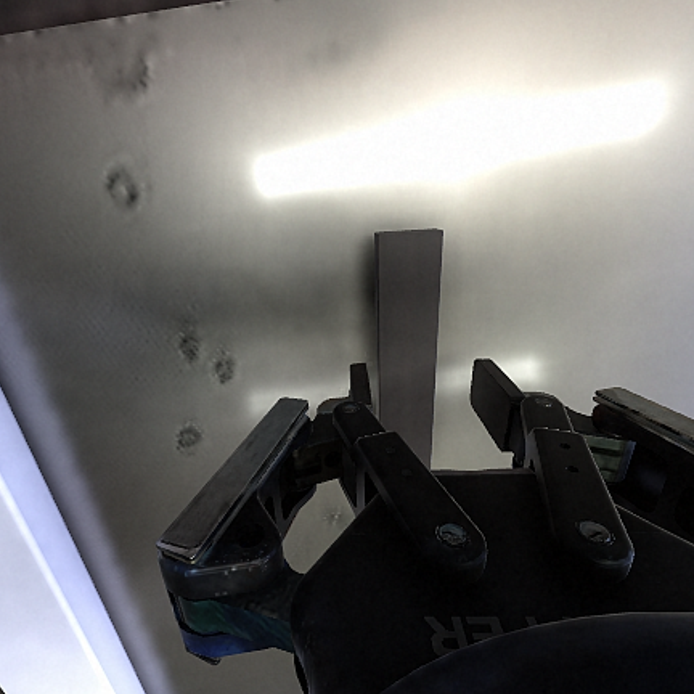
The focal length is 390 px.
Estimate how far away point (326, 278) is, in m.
0.171
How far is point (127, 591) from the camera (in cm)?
25.4
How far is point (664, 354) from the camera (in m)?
0.181
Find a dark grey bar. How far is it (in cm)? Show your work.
Location: (405, 306)
Opposite edges: (376, 348), (436, 348)
Apparent size = 436 - 376 = 60 px
Real size ≈ 2.6 cm
Distance from the camera = focal length · real size / apparent size = 390 · 2.6 / 60 = 16.9 cm
